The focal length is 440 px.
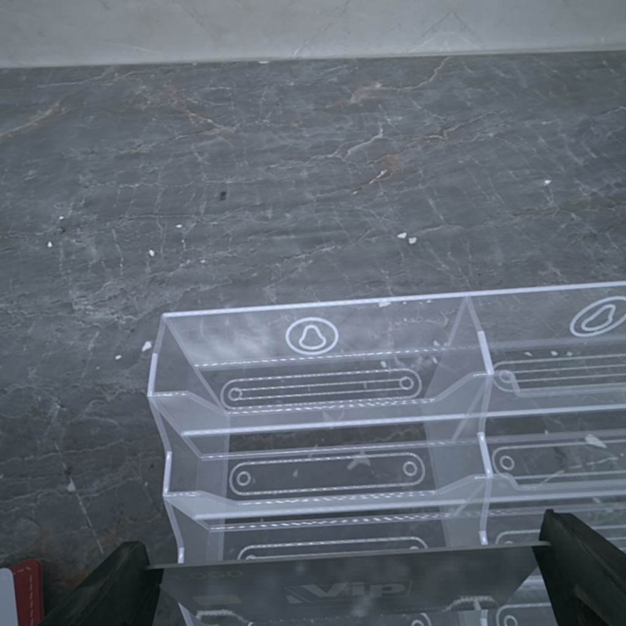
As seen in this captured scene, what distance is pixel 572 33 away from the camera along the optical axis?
401mm

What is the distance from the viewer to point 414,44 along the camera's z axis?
1.359 feet

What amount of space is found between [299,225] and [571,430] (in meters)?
0.194

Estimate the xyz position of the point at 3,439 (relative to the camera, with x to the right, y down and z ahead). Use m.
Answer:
(-0.159, 0.065, 0.225)

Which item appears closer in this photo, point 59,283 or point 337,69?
point 59,283

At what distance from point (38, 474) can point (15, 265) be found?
0.146 meters

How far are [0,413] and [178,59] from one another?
1.211 ft

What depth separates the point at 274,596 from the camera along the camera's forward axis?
0.357ft

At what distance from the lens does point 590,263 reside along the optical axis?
261 millimetres

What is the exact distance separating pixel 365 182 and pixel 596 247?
152 mm

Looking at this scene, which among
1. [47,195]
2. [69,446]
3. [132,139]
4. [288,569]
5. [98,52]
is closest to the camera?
[288,569]

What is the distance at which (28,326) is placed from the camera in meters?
0.261

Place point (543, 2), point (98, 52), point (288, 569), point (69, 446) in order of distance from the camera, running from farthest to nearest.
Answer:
point (98, 52) → point (543, 2) → point (69, 446) → point (288, 569)

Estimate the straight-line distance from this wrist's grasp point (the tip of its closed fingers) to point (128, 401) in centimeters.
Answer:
17.5

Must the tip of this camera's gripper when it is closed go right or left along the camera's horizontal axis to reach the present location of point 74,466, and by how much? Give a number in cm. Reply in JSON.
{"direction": "left", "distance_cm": 12.5}

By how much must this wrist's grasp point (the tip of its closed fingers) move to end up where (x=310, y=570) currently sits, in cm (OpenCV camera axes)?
(-0.7, 0.4, 0.2)

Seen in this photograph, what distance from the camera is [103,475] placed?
0.698 feet

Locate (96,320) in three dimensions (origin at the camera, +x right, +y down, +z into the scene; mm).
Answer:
(-129, 5, 261)

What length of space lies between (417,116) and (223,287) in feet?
0.690

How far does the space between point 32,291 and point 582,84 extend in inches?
17.29

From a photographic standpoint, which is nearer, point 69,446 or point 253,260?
point 69,446

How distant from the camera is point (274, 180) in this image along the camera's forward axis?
0.316 m

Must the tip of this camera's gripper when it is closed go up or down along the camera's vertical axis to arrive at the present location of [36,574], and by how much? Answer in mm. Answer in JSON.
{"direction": "down", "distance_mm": 55}

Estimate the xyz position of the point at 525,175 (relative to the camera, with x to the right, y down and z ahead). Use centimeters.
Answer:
(14.8, -9.6, 30.3)

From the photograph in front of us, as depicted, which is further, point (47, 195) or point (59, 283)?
point (47, 195)

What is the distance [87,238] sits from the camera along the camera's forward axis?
0.296 meters

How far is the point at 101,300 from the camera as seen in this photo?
0.268m
